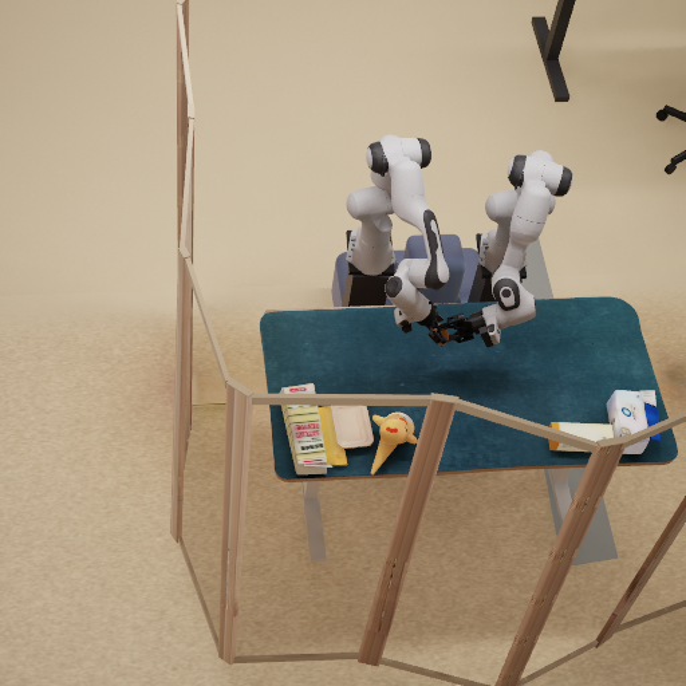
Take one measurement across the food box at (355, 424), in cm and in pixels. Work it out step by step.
Physical size ≈ 12.1 cm
Opposite edges: (334, 429), (369, 422)
Size in pixels = √((369 − 334)² + (429 − 422)²) = 36 px
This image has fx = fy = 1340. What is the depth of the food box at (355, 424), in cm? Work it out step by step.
Distance from the camera = focal length × physical size / size in pixels = 1340 × 12.1 / 36 = 450.4 cm
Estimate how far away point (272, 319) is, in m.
4.80
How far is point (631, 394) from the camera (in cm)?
463.8
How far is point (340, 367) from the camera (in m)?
4.71
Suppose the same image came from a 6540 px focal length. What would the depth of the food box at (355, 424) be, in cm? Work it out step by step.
Distance from the camera = focal length × physical size / size in pixels = 6540 × 12.1 / 36 = 2198.2 cm
